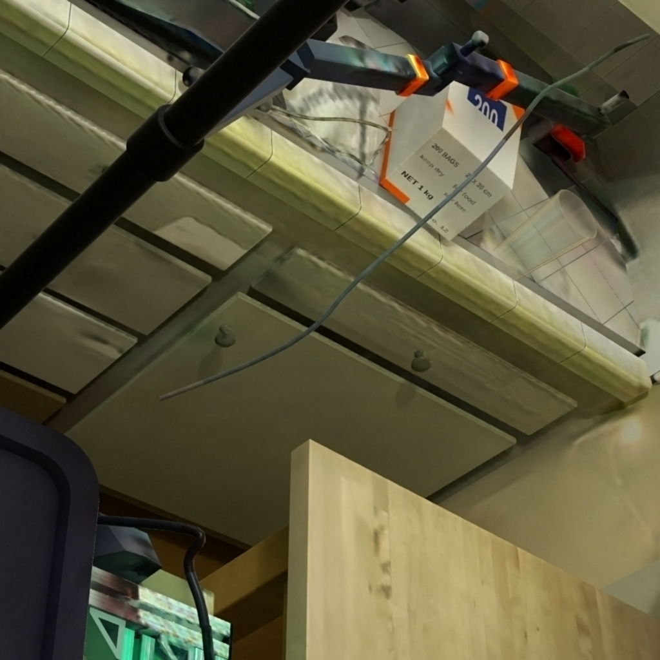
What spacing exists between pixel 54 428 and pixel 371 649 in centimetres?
100.6

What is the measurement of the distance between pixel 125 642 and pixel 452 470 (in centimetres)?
120.9

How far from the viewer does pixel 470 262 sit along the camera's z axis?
194.6 centimetres

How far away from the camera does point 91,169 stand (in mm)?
1766

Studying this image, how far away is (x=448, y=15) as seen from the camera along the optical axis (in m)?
2.137

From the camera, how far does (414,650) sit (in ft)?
4.599

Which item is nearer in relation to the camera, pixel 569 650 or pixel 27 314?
pixel 569 650

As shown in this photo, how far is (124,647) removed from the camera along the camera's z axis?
119.4 cm

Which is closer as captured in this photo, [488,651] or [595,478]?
[488,651]

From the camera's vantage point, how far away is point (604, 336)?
212.4 cm

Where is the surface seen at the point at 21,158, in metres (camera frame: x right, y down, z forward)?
(-0.395, -0.220, 1.747)

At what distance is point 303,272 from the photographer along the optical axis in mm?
1933

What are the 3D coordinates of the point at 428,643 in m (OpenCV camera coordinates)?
(0.103, 0.327, 1.423)

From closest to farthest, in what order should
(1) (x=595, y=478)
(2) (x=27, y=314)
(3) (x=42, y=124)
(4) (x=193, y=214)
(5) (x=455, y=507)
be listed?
1. (3) (x=42, y=124)
2. (4) (x=193, y=214)
3. (2) (x=27, y=314)
4. (1) (x=595, y=478)
5. (5) (x=455, y=507)

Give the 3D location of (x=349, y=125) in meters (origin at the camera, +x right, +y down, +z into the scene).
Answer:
(0.027, -0.281, 1.871)

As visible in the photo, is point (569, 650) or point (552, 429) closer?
point (569, 650)

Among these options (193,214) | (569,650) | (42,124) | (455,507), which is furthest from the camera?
(455,507)

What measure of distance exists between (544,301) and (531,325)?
0.175ft

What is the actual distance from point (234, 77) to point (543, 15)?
1560 millimetres

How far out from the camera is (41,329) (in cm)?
201.5

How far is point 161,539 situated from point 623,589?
898 millimetres

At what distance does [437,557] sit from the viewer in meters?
1.507

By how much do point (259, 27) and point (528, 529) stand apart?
1.573m
